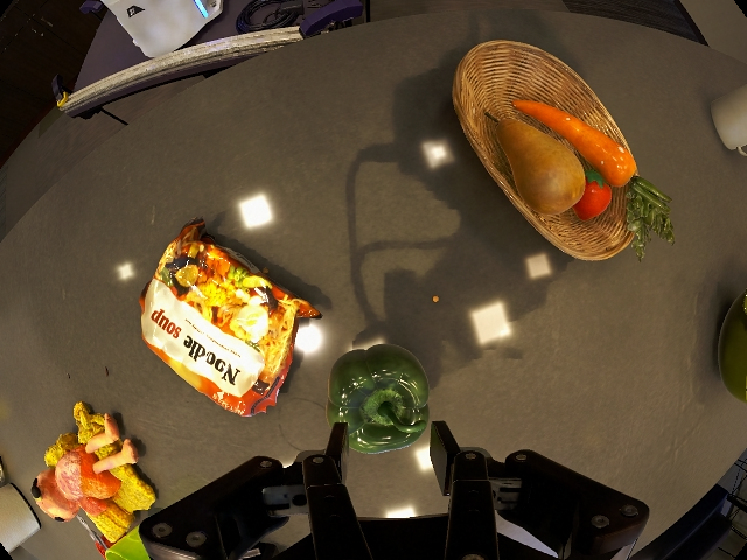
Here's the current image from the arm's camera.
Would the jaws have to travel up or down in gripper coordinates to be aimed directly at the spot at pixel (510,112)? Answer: up
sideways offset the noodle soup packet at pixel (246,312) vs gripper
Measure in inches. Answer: 4 inches left
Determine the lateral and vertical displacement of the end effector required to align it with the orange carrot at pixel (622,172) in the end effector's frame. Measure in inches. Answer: 8 inches right and 7 inches up
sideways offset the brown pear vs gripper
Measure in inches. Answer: 5 inches right
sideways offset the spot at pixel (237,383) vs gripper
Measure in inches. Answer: 5 inches left
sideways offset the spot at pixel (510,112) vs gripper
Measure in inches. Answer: 5 inches right
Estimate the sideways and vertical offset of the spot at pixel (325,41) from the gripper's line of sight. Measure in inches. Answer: 2 inches left and 14 inches up
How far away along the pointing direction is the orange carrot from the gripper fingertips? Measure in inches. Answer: approx. 2 inches
